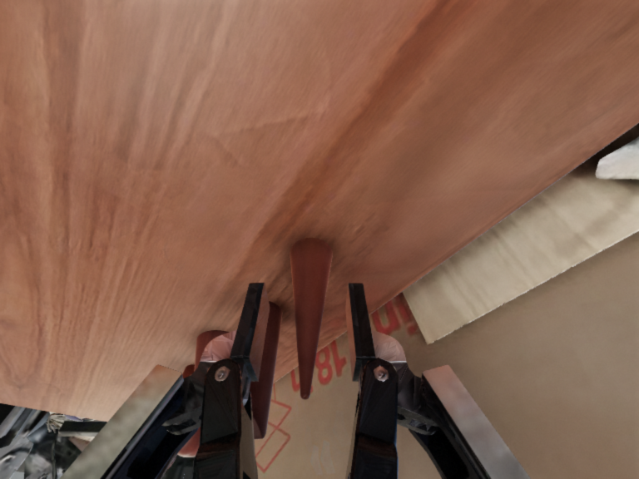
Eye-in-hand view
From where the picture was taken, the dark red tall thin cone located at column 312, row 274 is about 5.0 inches away.
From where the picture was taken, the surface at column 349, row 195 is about 5.0 inches away.
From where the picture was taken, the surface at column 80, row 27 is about 3.4 inches away.
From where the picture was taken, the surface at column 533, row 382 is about 4.8 inches away.
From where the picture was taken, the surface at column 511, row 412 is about 4.9 inches away.
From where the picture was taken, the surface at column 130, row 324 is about 7.8 inches away.
